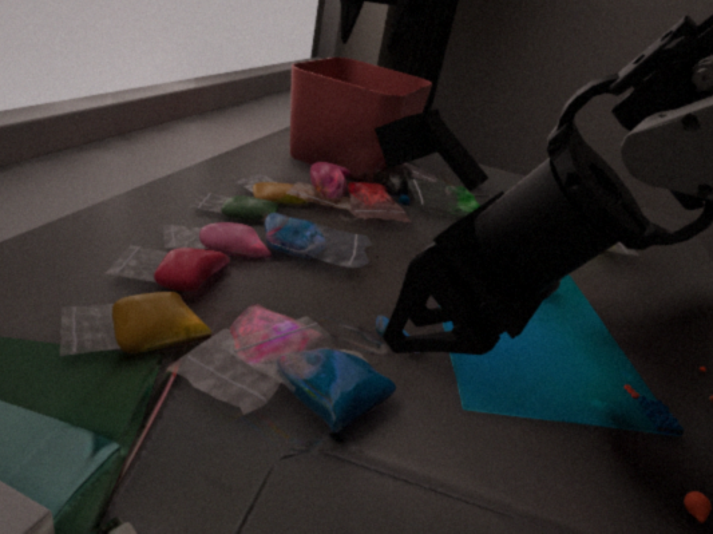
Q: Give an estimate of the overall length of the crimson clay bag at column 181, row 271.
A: 2.8 inches
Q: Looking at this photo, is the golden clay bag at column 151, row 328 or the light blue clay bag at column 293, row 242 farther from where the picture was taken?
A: The light blue clay bag
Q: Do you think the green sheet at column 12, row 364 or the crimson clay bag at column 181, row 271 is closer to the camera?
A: The green sheet
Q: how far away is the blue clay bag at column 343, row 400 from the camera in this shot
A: 11.7 inches
